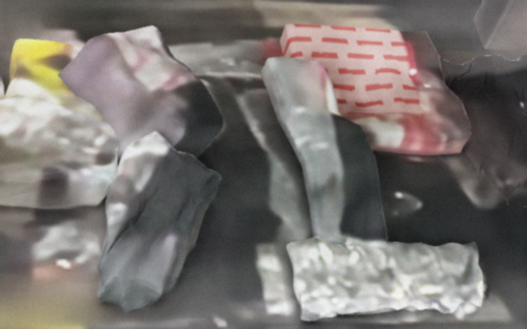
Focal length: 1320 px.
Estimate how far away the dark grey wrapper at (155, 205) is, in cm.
103.4
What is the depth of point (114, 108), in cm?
104.4
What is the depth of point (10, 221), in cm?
100.8
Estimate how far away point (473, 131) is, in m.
1.174
